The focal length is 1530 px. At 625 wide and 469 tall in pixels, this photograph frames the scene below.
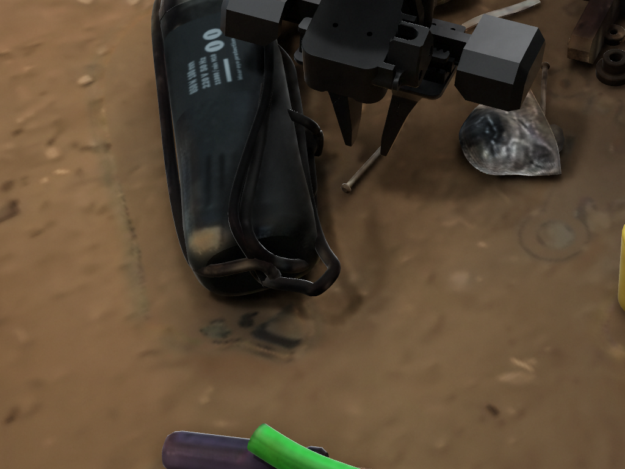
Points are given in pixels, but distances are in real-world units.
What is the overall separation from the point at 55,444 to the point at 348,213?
0.232m

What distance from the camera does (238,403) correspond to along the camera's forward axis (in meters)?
0.859

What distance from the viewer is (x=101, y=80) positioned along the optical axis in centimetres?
105.7

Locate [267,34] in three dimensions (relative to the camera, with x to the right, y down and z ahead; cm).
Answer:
(-2.6, -11.8, 89.9)

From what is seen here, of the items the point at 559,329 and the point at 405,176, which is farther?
the point at 405,176

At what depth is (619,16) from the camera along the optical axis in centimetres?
104.4

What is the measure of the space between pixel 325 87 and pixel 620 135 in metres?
0.224

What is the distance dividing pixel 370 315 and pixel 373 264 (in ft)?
0.128

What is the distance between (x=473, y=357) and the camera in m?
0.863

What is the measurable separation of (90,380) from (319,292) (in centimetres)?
14.4

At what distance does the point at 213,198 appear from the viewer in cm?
88.4

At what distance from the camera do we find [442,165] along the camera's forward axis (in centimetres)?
96.7

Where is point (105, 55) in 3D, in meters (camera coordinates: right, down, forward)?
(-0.146, -0.126, 1.074)

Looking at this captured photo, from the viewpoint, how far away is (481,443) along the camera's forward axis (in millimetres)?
824

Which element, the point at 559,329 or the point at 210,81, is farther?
the point at 210,81

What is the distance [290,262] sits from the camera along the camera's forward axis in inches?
34.40

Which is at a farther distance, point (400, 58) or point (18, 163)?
point (18, 163)
